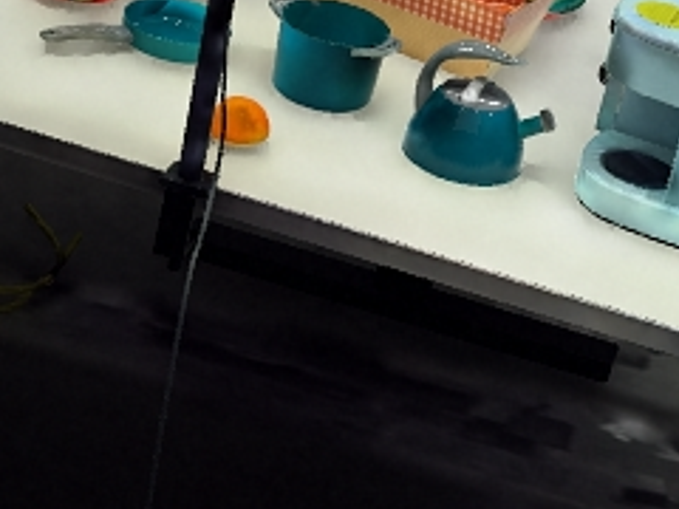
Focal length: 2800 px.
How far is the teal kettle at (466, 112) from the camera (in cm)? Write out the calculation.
Real size ≈ 11.9 cm
Endpoints: (416, 89), (523, 138)
Apparent size = sqrt((523 - 416)^2 + (138 - 89)^2) = 118 px
Depth = focal length * real size / apparent size = 2800 * 11.9 / 118 = 282.4 cm
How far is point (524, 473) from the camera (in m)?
3.833
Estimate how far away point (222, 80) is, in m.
2.599
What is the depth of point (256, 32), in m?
3.022
